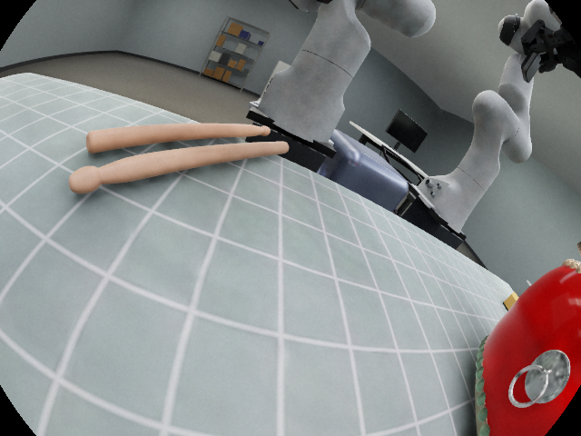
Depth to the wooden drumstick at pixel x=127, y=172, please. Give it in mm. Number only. 102
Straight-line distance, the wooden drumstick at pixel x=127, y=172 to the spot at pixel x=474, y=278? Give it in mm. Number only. 501
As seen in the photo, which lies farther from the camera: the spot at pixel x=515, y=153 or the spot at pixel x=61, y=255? spot at pixel x=515, y=153
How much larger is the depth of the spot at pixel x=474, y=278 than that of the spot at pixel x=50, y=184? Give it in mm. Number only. 244
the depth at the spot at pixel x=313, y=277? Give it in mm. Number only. 132
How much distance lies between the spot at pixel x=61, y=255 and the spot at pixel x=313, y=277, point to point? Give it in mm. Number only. 132
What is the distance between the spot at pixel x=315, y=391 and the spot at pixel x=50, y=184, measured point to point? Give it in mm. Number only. 169
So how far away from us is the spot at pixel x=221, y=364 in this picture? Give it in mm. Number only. 70
